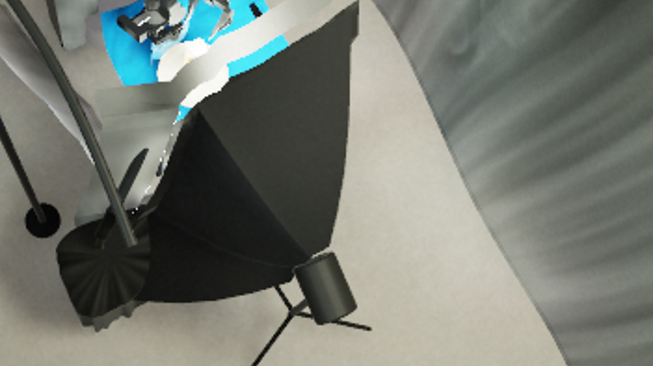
Give me the direct distance from pixel (125,62) to pixel (127,12). Report lengths in m. Number only.
0.15
How far away does pixel (125,62) sit from the point where this was shot (m)? Number only.
2.89
Give me the depth of pixel (127,12). Report lengths in m. Number only.
2.92
For this image, determine the depth of pixel (160,43). Report lengths in m. Number only.
2.72
Tell me how far into the scene pixel (140,38) sits, measured from the camera. Report lengths in m. Number only.
2.65
